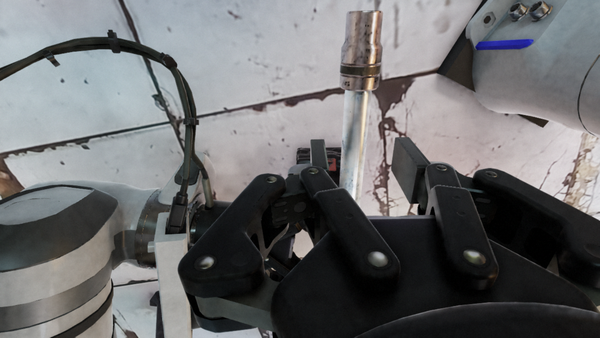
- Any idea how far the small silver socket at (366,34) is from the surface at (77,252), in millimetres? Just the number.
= 245
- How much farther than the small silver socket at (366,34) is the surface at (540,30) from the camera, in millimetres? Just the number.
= 130
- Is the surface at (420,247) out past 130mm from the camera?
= No
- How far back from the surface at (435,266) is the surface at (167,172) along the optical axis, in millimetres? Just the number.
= 368
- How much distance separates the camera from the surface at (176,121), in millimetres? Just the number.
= 410
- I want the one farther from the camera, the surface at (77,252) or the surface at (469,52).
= surface at (469,52)
